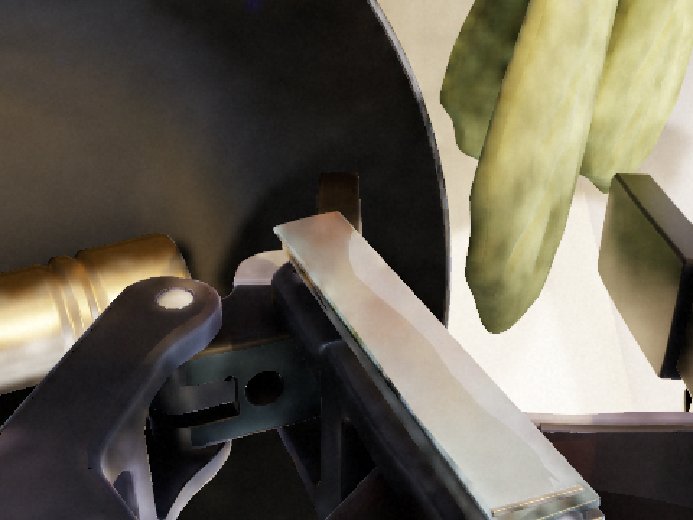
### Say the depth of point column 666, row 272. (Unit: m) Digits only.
0.140

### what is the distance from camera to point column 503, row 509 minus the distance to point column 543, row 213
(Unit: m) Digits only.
-0.093

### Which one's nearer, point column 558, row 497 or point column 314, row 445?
point column 558, row 497

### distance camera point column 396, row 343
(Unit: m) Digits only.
0.094

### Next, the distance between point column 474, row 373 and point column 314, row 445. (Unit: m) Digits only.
0.041

